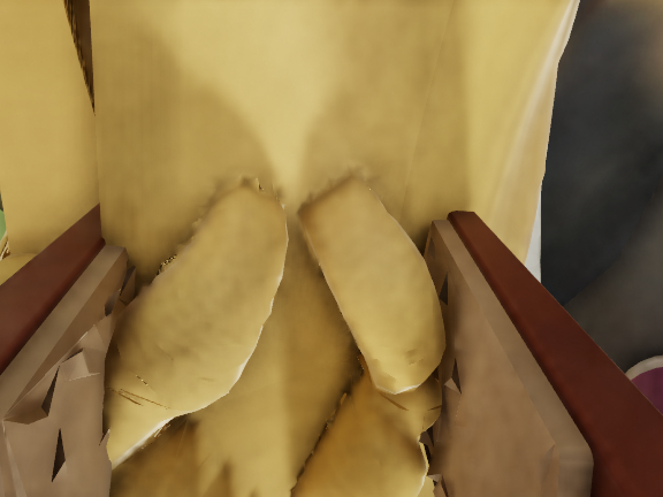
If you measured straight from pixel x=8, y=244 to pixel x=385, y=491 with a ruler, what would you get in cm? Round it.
Just about 6 cm.
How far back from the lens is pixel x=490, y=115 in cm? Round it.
6 cm from the camera.
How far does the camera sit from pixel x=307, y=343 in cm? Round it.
Around 6 cm.
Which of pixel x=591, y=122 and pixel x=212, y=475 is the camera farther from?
Farther: pixel x=591, y=122
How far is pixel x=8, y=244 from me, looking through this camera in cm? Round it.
I'd estimate 8 cm.
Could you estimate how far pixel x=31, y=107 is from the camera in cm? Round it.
Close to 7 cm.
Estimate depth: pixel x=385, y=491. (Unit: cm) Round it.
It's about 5 cm away.
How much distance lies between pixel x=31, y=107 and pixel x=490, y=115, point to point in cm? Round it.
Looks like 5 cm.
